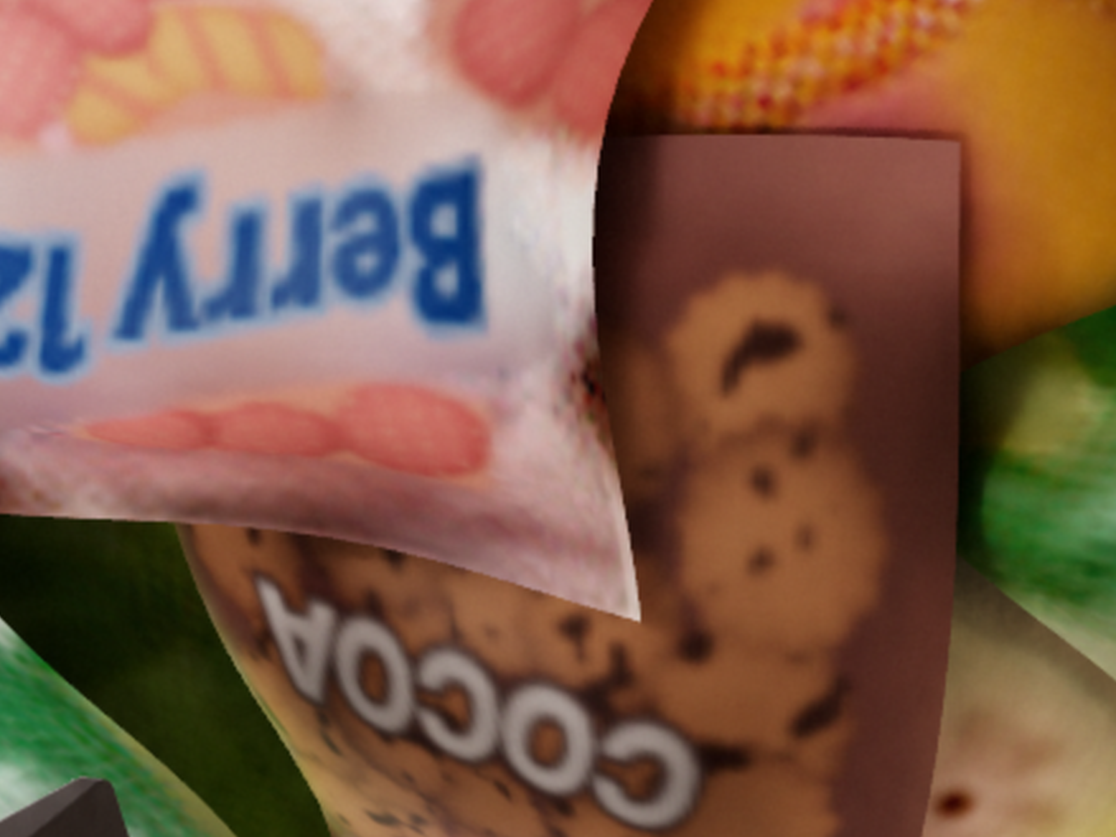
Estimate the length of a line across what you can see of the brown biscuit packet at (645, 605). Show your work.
True size ≈ 7.8 cm
Edge pixels: (196, 586), (950, 618)
Size in the image = √((950 - 196)² + (618 - 586)²) = 755 px
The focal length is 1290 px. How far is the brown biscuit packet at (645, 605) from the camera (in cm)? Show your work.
Depth = focal length × true size / size in the image = 1290 × 7.8 / 755 = 13.3 cm
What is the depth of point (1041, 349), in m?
0.138
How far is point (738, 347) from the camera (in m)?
0.125
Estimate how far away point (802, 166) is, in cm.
13.1
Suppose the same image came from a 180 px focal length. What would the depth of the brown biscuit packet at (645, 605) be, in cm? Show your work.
Depth = focal length × true size / size in the image = 180 × 7.8 / 755 = 1.9 cm
